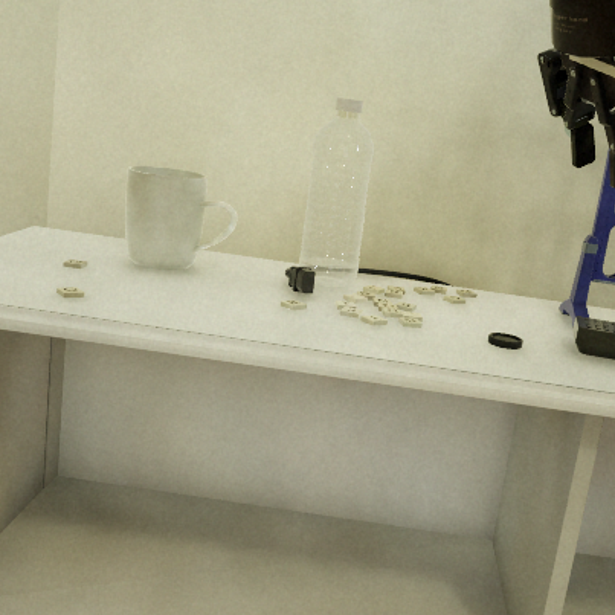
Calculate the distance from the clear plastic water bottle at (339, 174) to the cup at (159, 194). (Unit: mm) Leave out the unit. 184
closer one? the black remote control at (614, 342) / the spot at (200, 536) black remote control at (614, 342)
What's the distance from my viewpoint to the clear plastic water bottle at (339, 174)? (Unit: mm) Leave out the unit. 920
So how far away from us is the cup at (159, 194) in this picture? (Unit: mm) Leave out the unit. 906
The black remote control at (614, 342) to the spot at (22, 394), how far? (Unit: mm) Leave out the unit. 627
